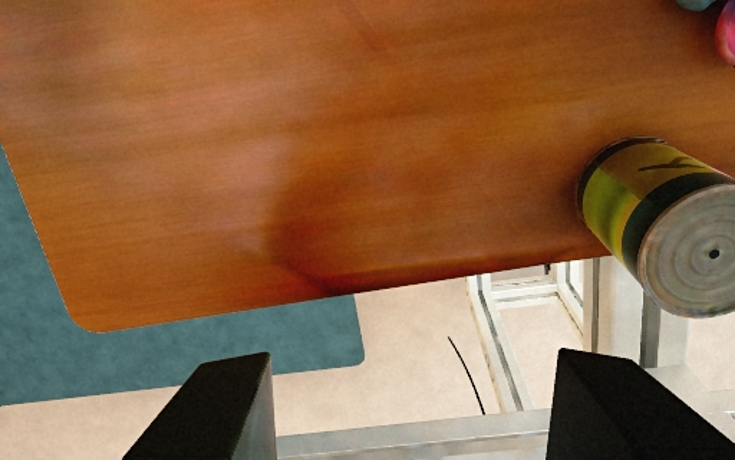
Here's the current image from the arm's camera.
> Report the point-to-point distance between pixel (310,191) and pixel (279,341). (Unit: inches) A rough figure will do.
38
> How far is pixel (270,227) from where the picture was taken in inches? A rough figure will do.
9
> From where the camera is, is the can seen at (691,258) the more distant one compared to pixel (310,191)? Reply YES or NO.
NO.
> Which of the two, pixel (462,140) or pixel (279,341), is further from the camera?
pixel (279,341)
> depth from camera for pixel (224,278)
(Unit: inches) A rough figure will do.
9
